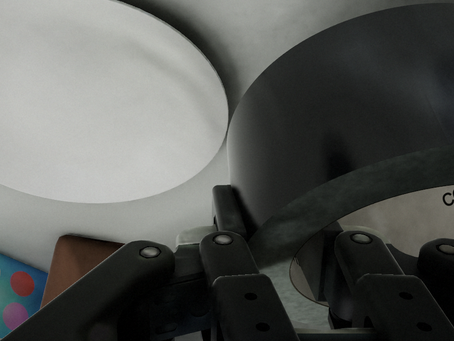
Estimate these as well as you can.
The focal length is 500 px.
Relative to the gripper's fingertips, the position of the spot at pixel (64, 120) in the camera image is higher.
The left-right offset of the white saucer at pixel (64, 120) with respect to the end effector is 8.5 centimeters left.
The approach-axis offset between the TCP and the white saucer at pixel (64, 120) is 8.6 centimeters.
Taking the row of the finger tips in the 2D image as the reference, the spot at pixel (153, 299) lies below it.
